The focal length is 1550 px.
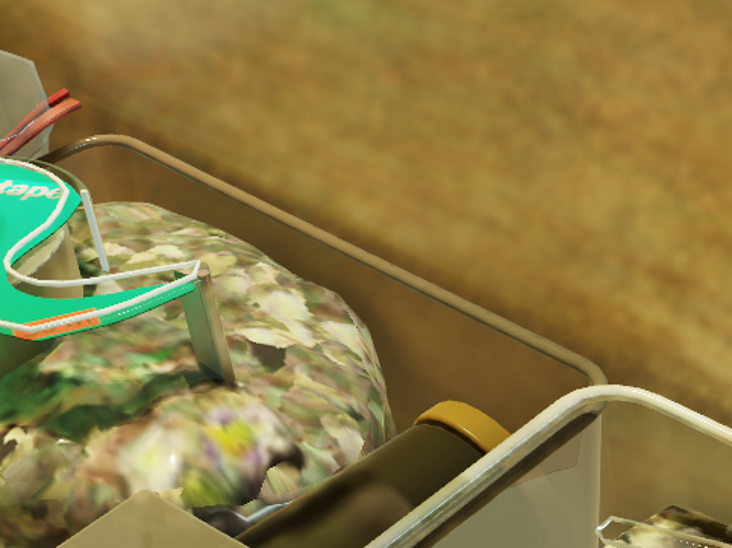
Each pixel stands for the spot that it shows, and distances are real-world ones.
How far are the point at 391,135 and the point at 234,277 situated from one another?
0.045 metres

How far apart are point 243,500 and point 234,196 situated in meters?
0.084

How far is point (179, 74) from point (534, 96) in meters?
0.101

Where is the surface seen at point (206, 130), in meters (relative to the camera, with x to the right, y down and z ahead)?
(-0.032, -0.029, 0.320)

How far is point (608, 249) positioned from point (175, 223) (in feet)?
0.354

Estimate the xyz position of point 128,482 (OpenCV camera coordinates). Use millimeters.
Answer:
(-38, 33, 250)

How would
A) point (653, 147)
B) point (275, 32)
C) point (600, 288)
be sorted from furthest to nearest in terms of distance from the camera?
point (275, 32) > point (600, 288) > point (653, 147)

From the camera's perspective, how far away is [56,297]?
10.96 inches

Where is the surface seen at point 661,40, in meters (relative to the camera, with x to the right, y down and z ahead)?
(0.041, -0.032, 0.215)

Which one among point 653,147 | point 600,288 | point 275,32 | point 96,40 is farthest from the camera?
point 96,40

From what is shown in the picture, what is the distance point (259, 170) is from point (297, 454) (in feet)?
0.249

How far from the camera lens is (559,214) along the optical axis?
248mm

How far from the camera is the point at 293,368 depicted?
27.5 cm

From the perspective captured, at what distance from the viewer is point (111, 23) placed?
12.97 inches

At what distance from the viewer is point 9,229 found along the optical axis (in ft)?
0.931

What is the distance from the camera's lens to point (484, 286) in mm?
273

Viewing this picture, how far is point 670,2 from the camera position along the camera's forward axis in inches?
8.30

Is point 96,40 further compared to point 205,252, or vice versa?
point 96,40

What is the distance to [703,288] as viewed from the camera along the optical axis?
0.231 meters

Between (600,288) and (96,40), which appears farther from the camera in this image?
(96,40)

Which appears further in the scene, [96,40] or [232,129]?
[96,40]

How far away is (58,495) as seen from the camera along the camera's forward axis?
25.5cm

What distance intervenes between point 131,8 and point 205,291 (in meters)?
0.086
